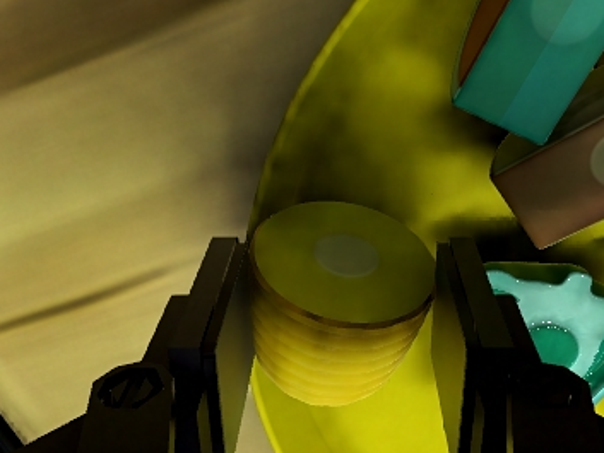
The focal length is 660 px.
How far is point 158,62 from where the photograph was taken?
159 millimetres

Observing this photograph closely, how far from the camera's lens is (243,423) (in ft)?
0.68

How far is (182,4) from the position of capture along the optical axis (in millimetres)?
152

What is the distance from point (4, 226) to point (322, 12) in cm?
10.3

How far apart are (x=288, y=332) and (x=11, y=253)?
0.10 m

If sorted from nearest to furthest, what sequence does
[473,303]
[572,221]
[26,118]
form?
[473,303] < [572,221] < [26,118]

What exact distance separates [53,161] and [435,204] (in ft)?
0.32

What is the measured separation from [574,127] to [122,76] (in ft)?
0.34

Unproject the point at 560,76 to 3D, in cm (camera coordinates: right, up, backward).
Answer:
(5.0, 2.9, -12.2)

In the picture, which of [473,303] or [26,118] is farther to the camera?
[26,118]

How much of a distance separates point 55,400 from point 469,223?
0.14 m

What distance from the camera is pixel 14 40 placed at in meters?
0.16

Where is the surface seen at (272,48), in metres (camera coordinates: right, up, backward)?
(-0.007, 0.042, -0.154)

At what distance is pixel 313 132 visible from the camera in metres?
0.15

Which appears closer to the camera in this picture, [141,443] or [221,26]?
[141,443]

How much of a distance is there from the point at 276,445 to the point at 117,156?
0.09m

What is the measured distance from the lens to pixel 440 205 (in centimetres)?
16.4

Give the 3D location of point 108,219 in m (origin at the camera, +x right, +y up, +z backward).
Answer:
(-0.051, 0.002, -0.179)

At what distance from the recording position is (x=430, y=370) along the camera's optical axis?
187mm

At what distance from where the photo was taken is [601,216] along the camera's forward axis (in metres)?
0.14

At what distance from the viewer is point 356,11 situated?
0.414ft

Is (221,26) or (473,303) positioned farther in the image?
(221,26)

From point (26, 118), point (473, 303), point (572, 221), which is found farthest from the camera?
point (26, 118)
